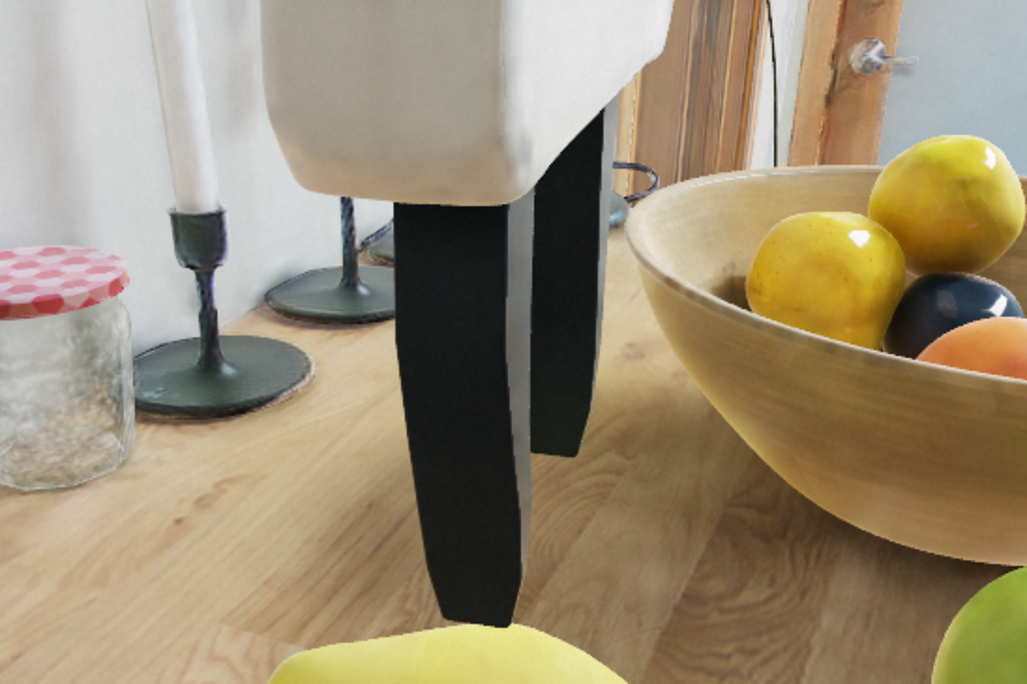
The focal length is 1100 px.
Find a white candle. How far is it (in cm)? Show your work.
Location: (177, 94)
Endpoints: (161, 108), (206, 102)
Size in the image = sqrt((206 - 161)^2 + (108 - 102)^2) = 45 px
Physical size ≈ 2.2 cm
Distance = focal length * physical size / size in the image = 1100 * 2.2 / 45 = 53.8 cm
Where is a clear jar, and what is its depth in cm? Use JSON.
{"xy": [49, 385], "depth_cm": 47.9}
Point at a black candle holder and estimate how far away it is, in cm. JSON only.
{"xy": [364, 293], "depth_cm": 74.5}
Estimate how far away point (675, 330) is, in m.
0.424
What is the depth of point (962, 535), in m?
0.399
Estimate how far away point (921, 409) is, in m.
0.343
